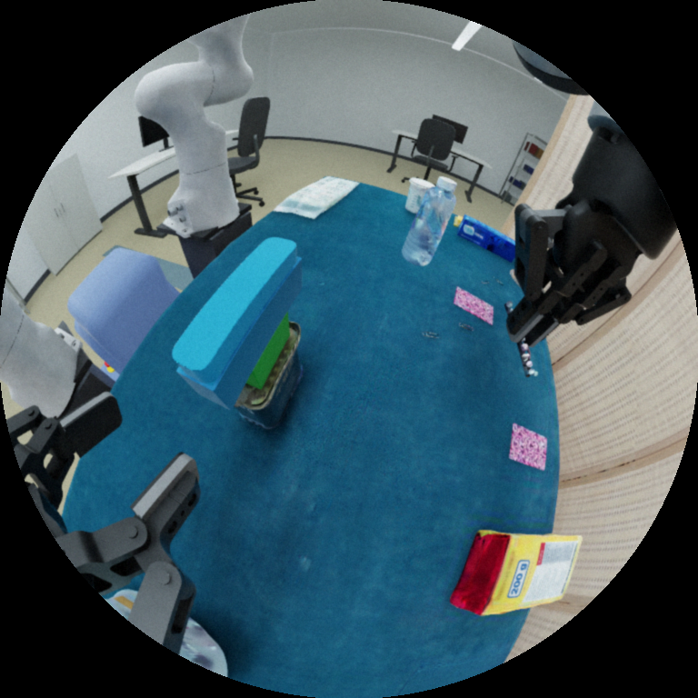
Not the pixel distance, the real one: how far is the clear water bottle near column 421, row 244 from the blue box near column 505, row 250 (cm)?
34.6 centimeters

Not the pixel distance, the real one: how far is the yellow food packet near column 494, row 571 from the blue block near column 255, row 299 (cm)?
33.0 centimeters

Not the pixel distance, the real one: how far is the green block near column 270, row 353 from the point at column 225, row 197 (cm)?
44.8 centimeters

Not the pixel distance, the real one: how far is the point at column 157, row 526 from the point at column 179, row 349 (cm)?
9.0 centimeters

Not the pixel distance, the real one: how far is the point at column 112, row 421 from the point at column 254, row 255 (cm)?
14.3 centimeters

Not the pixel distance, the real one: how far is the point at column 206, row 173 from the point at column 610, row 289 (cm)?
61.2 centimeters

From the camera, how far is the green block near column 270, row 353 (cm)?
19.0 centimeters

